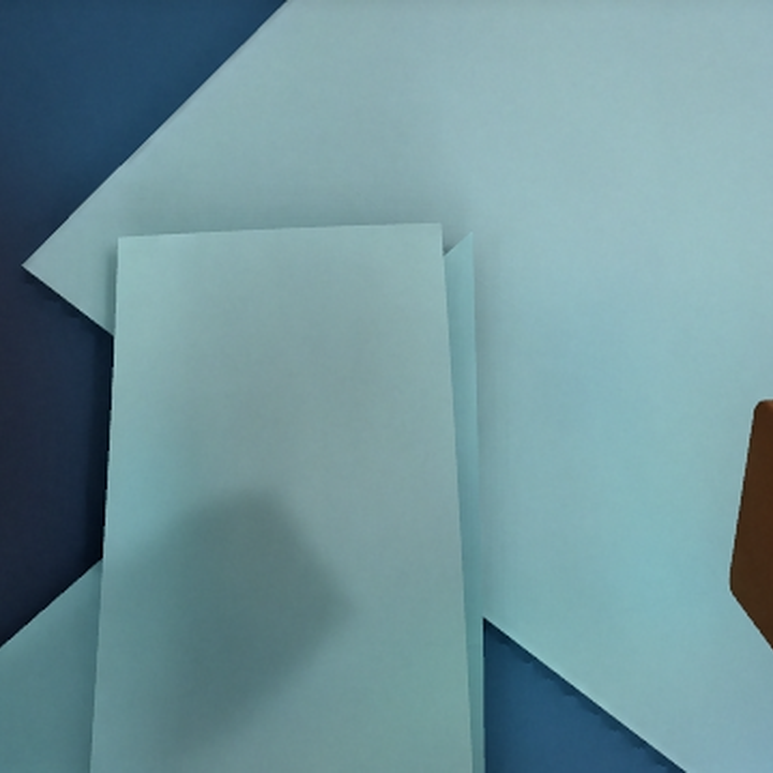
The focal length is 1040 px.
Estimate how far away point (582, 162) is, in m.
0.143
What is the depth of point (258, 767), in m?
0.107
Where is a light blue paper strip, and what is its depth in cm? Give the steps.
Position in the image: (321, 426)
Endpoints: (107, 498), (459, 498)
Size in the image = 459 - 107 = 352 px
Physical size ≈ 4.1 cm
Depth = focal length · physical size / size in the image = 1040 · 4.1 / 352 = 12.1 cm
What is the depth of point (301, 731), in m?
0.107
